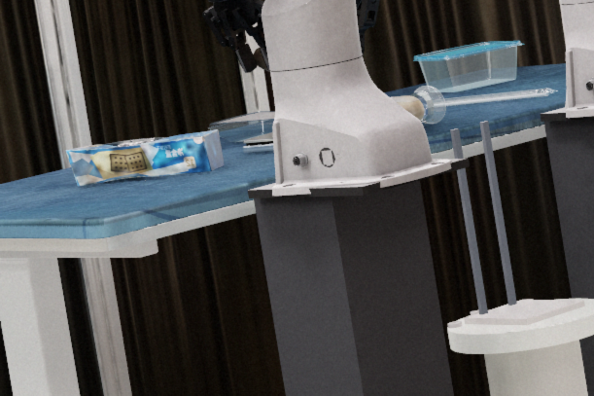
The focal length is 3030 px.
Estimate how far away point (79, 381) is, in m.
4.394
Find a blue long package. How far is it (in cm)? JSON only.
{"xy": [97, 165], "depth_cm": 398.1}
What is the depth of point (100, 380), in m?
4.421
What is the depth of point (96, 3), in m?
4.485
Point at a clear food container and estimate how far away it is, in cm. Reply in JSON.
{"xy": [461, 71], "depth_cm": 447.4}
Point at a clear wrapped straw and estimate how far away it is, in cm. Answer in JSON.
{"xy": [526, 93], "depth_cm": 420.9}
